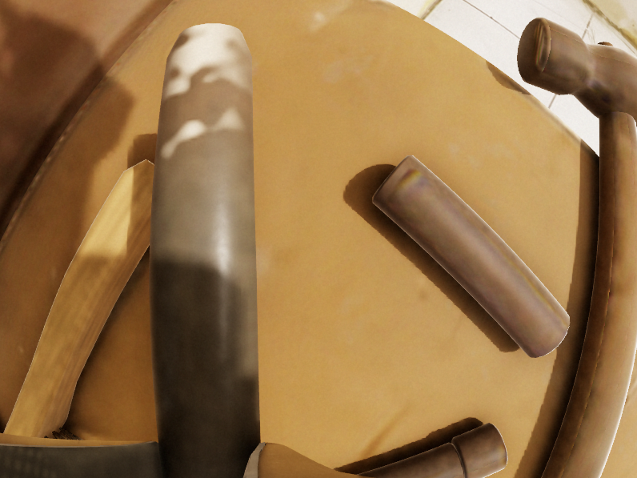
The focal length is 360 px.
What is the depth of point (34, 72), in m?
0.106
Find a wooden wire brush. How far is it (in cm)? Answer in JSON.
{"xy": [111, 255], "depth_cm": 10.1}
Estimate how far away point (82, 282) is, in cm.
10.1
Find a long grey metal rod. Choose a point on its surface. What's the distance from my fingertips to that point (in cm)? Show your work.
Where the fingertips would meet: pixel (210, 472), depth ~ 5.9 cm
Long grey metal rod: pixel (207, 210), depth ~ 5.6 cm
Ahead = object depth - fingertip depth = 5.6 - 5.9 = -0.3 cm
Right of the fingertips ~ 0.1 cm
Down from the fingertips ~ -4.7 cm
Straight-line distance = sqrt(ahead**2 + right**2 + down**2) = sqrt((-0.3)**2 + 0.1**2 + (-4.7)**2) = 4.7 cm
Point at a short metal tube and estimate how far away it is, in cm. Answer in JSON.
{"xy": [470, 250], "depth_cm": 9.1}
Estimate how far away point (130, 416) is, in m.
0.122
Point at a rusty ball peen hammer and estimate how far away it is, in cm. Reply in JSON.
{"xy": [614, 100], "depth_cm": 8.4}
